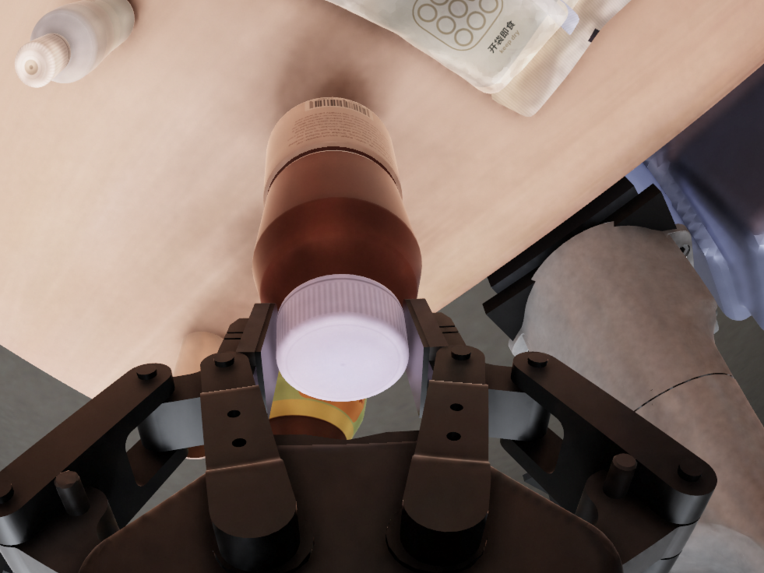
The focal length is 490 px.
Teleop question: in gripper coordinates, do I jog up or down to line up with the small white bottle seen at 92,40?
up
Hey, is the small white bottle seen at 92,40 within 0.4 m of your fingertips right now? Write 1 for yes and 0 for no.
1
